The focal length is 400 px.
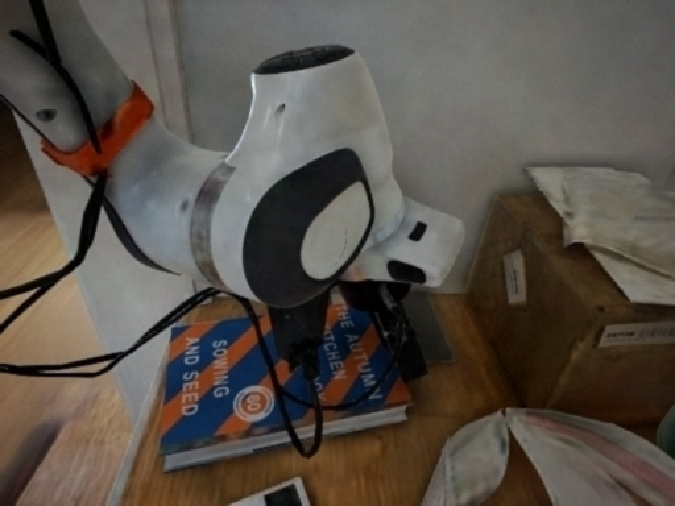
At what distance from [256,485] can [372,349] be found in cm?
17.3

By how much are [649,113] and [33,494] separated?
1460 millimetres

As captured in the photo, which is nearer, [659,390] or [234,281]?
[234,281]

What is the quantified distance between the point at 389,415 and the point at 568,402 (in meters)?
0.17

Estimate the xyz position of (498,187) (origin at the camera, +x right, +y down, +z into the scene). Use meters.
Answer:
(0.202, -0.082, 0.507)

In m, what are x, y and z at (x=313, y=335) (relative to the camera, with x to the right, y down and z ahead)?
(-0.019, 0.065, 0.319)

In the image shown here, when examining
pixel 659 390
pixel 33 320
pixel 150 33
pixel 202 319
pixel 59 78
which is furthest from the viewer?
pixel 33 320

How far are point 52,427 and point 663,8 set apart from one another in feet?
5.13

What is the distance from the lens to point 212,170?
9.67 inches

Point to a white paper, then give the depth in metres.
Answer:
[617,266], 0.358 metres

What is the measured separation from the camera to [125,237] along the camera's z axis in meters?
0.29

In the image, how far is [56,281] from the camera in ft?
0.94

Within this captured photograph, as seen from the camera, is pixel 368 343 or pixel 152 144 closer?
pixel 152 144

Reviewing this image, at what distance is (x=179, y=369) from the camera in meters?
0.41

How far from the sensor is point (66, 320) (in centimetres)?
151.7

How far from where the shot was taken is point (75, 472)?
1.06m

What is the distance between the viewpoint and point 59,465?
1.07 meters

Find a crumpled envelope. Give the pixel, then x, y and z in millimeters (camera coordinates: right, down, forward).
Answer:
(645, 247), at (288, -6, 379)

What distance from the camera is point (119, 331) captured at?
1.839 ft
